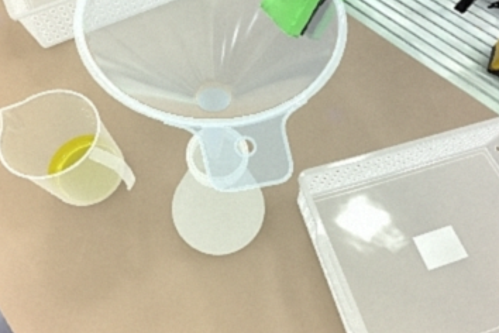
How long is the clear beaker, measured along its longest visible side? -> ~129 millimeters
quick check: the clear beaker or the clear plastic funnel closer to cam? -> The clear plastic funnel
